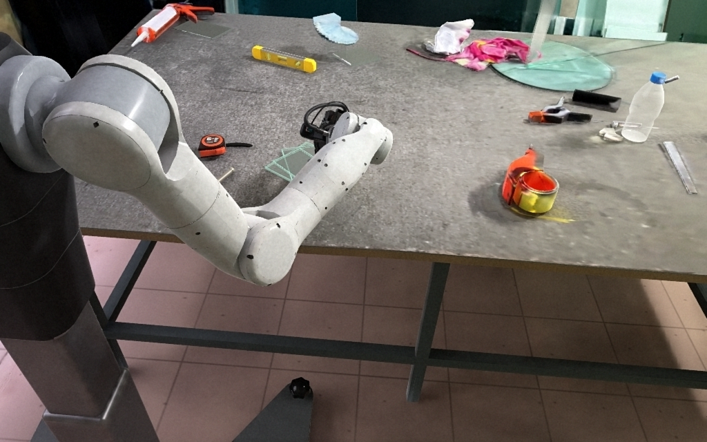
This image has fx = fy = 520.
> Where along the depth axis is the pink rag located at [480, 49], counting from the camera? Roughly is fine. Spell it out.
six feet
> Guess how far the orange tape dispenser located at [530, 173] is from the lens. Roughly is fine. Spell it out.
four feet
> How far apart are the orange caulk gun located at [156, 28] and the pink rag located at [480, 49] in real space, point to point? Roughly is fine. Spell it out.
four feet
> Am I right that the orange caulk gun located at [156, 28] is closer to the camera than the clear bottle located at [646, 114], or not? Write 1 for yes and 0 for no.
0
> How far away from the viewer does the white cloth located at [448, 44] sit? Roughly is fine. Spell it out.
six feet
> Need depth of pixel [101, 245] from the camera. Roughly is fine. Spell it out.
seven feet
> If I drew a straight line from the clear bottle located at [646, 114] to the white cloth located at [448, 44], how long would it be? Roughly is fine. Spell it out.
two feet
